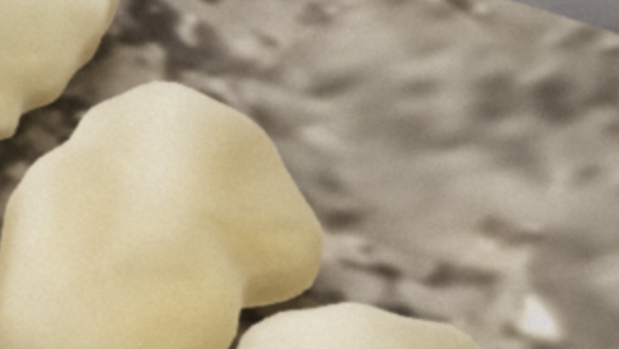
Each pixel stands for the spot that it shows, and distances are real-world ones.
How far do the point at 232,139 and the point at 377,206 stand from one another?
0.133 ft

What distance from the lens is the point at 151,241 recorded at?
1.798ft

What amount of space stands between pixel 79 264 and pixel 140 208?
14 mm

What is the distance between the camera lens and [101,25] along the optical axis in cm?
62.2

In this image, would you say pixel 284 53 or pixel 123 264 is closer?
pixel 123 264

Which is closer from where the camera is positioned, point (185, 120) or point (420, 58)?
point (185, 120)

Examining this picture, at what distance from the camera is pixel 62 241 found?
1.808 ft

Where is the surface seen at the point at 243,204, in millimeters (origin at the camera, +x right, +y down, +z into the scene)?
(-10, 5, 561)

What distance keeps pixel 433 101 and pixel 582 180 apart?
32mm

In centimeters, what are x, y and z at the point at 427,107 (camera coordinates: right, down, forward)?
(2.1, -1.2, 62.4)

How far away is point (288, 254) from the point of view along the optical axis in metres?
0.569

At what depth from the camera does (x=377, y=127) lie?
24.37 inches

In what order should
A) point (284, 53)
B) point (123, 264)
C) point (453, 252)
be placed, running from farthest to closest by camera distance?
1. point (284, 53)
2. point (453, 252)
3. point (123, 264)

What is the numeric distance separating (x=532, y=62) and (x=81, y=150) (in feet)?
0.331

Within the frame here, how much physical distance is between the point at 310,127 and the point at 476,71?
34 mm

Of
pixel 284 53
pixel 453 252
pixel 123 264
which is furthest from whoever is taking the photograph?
pixel 284 53

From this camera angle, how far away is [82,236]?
1.800 feet

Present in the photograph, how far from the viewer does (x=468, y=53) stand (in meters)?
0.637

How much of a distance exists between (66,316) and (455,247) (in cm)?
7.8

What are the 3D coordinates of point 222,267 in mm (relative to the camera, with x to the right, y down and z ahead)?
(-13, 14, 556)

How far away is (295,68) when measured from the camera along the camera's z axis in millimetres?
631

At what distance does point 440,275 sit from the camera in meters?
0.590

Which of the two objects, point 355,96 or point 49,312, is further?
point 355,96
